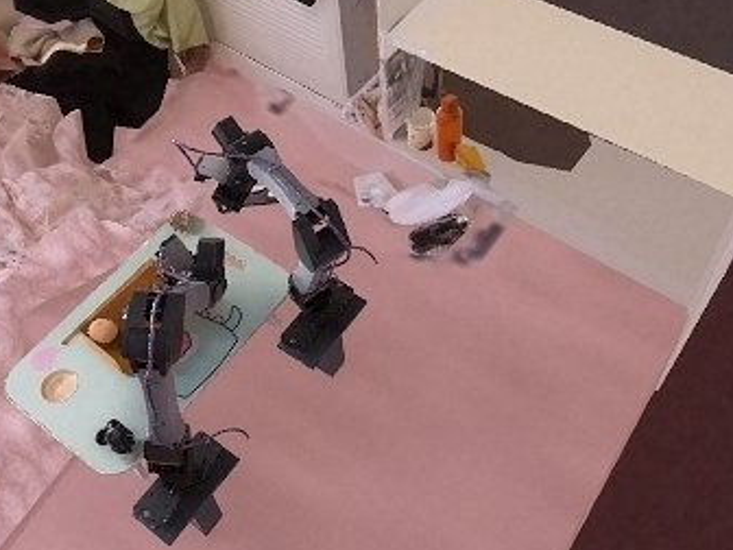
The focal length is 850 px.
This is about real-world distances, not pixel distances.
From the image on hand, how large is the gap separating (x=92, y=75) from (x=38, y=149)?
341mm

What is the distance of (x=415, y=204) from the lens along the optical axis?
239.4cm

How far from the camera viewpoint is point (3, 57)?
2730 mm

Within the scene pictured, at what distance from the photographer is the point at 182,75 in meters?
2.74

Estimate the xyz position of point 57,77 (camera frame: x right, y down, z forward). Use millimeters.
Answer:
(-995, -657, 2701)

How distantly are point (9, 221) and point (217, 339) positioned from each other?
747 mm

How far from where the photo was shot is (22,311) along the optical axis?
2.30m

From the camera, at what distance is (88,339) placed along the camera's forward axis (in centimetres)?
195.5

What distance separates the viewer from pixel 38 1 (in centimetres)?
276.7

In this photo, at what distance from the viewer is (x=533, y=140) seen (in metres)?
2.27

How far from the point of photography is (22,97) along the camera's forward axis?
2648 mm

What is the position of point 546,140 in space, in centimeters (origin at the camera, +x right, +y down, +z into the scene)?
(48.1, -37.8, 224.0)

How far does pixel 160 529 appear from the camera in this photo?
5.798ft

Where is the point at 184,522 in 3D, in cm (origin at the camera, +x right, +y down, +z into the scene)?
(-36.3, 47.4, 177.1)
